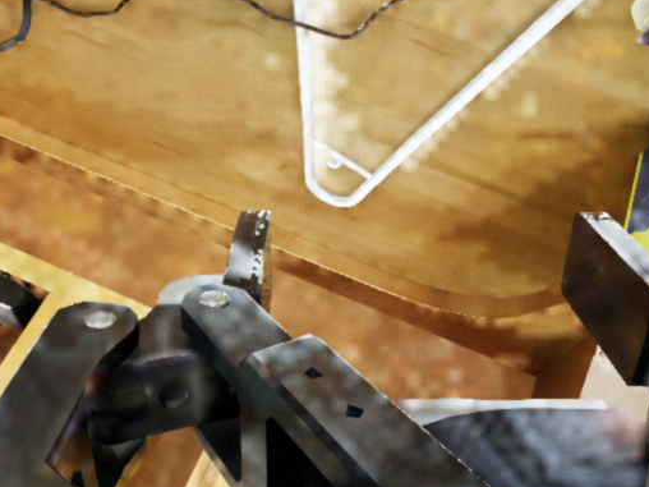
Depth estimate for the white hanger @ (569, 4), please. A rough figure will do.
about 12 inches

Depth estimate for the surface at (627, 131), please. A rough figure will do.
about 15 inches

Depth estimate for the surface at (285, 159), please. A rough figure will do.
about 20 inches

Depth estimate for the surface at (252, 481), please. A rough figure will do.
about 4 inches

Depth estimate for the surface at (612, 106), please. A rough figure will do.
about 14 inches

Depth estimate for the surface at (633, 473), please. A rough figure will do.
about 3 inches

